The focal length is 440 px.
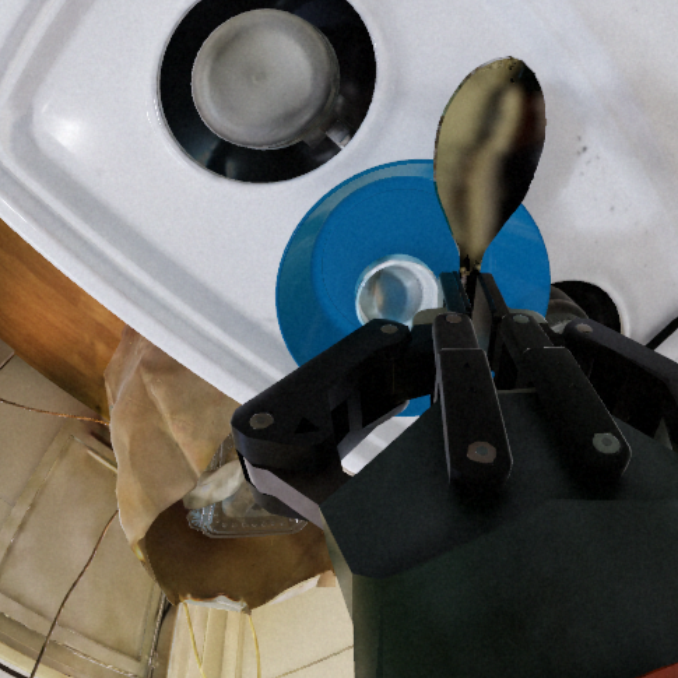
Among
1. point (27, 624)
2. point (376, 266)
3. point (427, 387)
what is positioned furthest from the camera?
point (27, 624)

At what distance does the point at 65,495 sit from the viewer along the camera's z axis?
1.094m

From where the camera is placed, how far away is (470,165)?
14.0cm

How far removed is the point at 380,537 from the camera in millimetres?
69

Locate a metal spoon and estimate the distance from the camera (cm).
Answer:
(474,130), 13.4 cm

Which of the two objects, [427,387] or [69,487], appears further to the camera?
[69,487]

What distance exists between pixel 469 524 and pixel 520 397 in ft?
0.130

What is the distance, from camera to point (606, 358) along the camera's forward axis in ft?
0.349

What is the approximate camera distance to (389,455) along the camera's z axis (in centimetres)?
8.7

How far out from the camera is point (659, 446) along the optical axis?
77mm

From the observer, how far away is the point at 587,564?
1.35 inches

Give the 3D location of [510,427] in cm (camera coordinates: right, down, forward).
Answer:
(3.7, 1.9, 8.8)

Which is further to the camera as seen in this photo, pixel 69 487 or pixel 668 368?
pixel 69 487

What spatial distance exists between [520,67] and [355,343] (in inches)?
4.16

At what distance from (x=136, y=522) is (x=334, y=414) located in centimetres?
32.9

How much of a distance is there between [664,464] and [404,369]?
0.239 feet

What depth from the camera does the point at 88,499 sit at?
1.146 metres

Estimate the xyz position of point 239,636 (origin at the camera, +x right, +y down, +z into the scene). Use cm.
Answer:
(-29.2, 81.0, 99.3)
